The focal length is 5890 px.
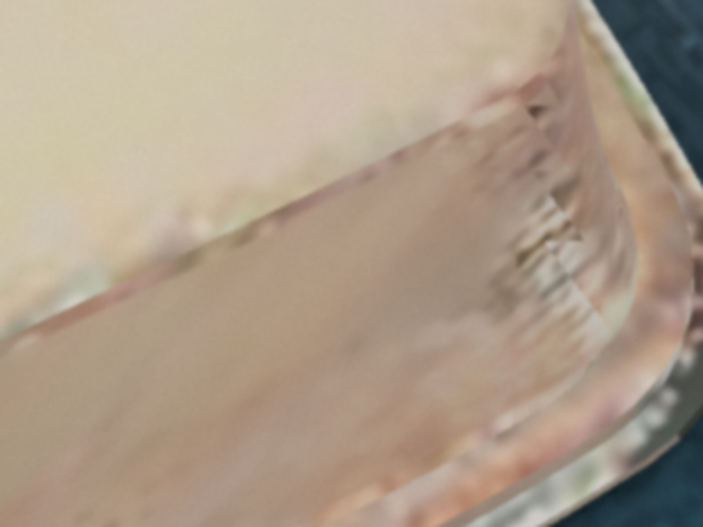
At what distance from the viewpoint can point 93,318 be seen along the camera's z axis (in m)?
0.509

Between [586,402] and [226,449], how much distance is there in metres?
0.041

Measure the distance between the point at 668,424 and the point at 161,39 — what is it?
75 millimetres

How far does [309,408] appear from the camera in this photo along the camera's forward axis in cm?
53.6

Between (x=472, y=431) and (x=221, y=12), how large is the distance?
57mm

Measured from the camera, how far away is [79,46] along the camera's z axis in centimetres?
51.4

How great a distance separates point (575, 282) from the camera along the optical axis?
0.546m

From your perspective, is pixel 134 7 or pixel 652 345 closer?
pixel 134 7

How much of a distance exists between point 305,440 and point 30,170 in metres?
0.045

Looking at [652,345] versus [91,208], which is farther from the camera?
[652,345]

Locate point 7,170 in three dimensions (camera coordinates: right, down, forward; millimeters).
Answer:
(-30, -8, 509)

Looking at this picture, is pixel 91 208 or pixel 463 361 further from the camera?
pixel 463 361

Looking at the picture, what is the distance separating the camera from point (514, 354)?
0.548 metres

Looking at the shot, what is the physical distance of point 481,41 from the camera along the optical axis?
0.518m

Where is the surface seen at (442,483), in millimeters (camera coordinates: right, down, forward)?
(9, 21, 552)

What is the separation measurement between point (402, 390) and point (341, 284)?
0.021 metres

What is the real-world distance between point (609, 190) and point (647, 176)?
1.9cm

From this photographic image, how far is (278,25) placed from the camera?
517mm

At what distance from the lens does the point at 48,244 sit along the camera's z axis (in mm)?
507

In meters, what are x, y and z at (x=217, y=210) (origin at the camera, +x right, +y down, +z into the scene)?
(-0.012, -0.005, 0.510)

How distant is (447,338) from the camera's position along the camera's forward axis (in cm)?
54.0
